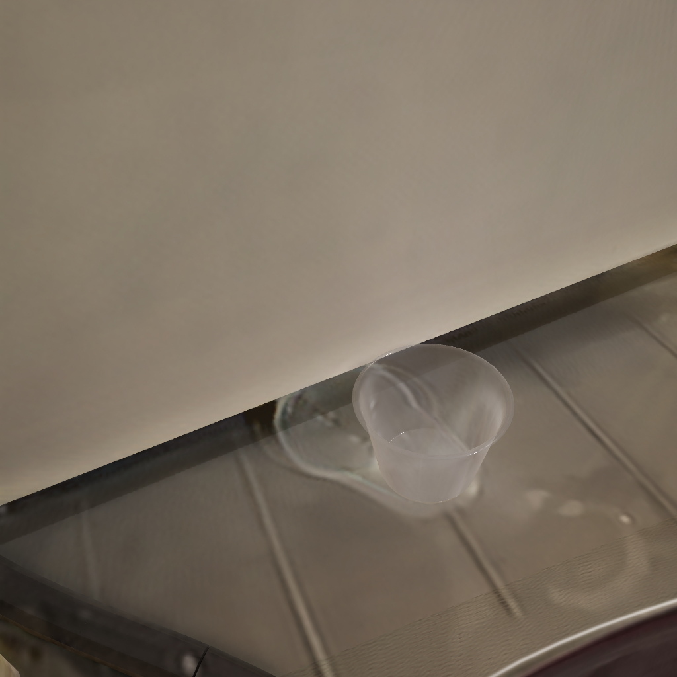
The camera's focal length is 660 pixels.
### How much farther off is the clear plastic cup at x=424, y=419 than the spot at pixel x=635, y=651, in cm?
By about 5.3 cm.

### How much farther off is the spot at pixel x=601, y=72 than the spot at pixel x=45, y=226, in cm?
By about 6.1 cm.

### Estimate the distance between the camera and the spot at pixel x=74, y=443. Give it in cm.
22.6 cm.

